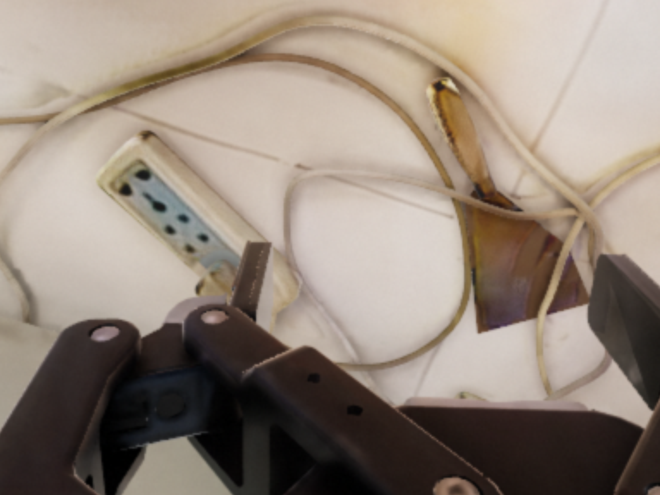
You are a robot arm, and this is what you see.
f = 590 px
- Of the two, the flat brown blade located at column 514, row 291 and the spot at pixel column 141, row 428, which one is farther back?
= flat brown blade located at column 514, row 291
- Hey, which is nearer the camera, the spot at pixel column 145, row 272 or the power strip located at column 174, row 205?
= power strip located at column 174, row 205
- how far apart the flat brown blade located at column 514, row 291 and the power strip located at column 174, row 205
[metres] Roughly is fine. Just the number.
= 0.26
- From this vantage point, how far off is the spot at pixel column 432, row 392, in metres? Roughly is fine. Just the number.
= 0.52
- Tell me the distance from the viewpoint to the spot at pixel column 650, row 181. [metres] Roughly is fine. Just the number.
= 0.40
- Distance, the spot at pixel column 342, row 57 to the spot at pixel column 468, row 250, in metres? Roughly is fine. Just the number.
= 0.17
